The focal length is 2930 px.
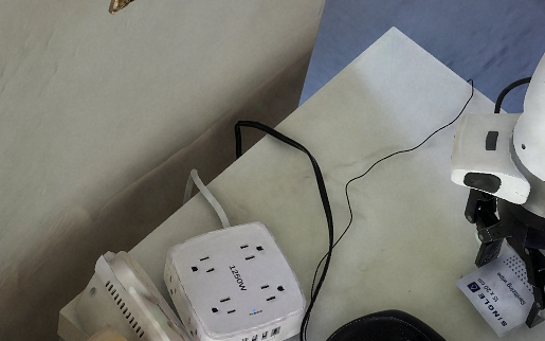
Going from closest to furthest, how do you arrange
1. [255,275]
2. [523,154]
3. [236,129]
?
[523,154]
[255,275]
[236,129]

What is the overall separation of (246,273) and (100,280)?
0.130 meters

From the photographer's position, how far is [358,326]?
2547mm

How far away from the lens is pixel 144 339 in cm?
250.1

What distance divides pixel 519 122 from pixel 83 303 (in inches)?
16.61

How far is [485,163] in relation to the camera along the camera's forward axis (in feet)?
7.982

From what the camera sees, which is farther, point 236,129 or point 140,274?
point 236,129

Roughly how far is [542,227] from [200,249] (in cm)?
31.3

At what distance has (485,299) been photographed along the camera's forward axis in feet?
8.528

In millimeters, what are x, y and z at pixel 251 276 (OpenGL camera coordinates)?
(-19, -93, -2567)

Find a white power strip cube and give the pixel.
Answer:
(222, 295)

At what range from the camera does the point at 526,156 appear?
2.408 meters

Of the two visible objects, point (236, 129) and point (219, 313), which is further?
point (236, 129)

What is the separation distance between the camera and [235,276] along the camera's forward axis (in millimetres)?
2565

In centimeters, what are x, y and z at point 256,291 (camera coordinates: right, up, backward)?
(-1.4, -10.6, -256.0)

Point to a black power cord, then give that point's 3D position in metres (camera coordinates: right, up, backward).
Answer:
(238,136), at (-0.032, 0.032, -2.747)

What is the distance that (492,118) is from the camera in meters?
2.463

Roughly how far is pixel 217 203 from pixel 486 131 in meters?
0.298

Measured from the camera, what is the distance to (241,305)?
2.550 m
